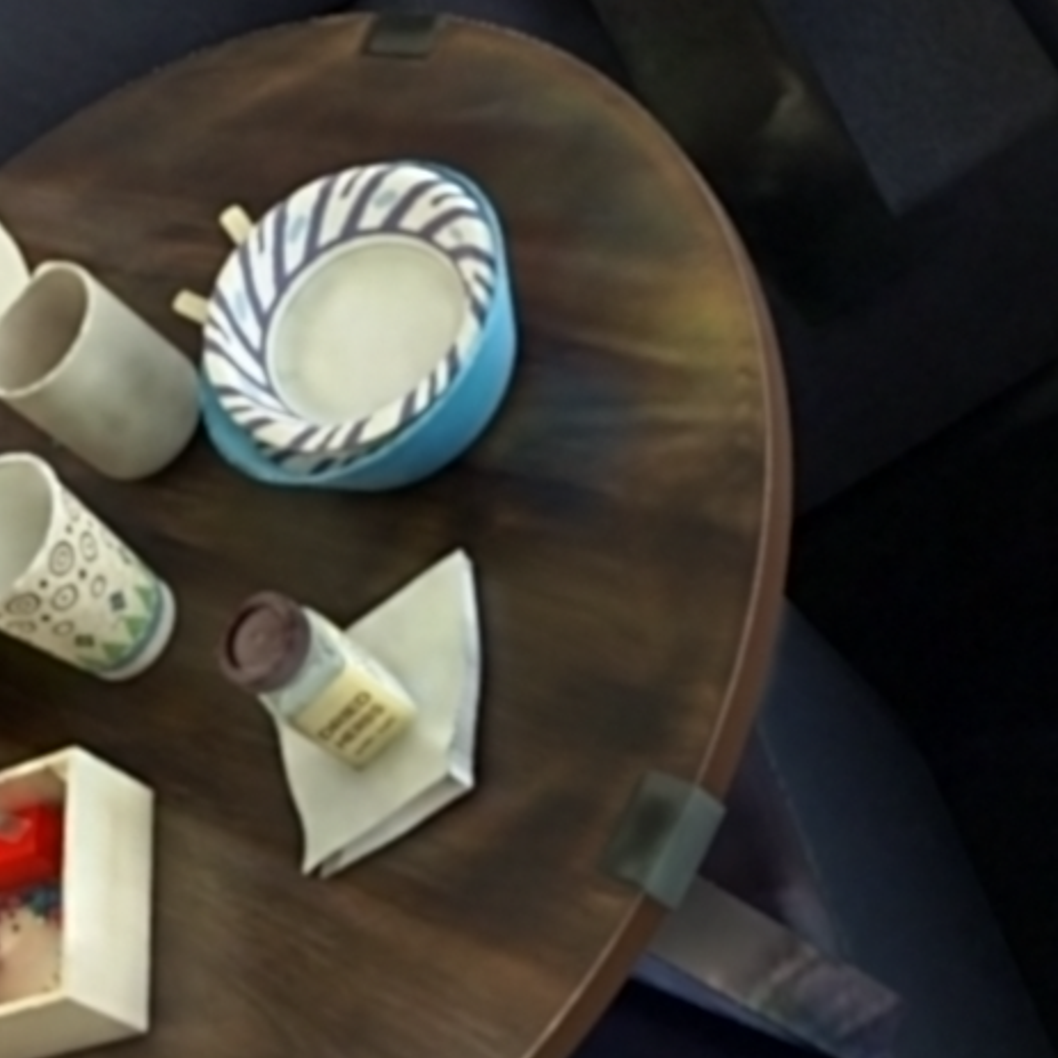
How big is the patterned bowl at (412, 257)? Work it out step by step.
Actual span: about 15.2 cm
Edges: (237, 420), (463, 194)
Span in the image = sqrt((463 - 237)^2 + (420 - 194)^2) = 320 px
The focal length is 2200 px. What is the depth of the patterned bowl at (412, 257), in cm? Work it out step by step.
Distance = focal length * actual span / span in the image = 2200 * 15.2 / 320 = 104.5 cm
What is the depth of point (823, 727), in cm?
166.6
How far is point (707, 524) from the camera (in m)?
0.987
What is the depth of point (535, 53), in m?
1.157
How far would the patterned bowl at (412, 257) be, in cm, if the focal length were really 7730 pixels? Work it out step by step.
Distance = focal length * actual span / span in the image = 7730 * 15.2 / 320 = 367.2 cm
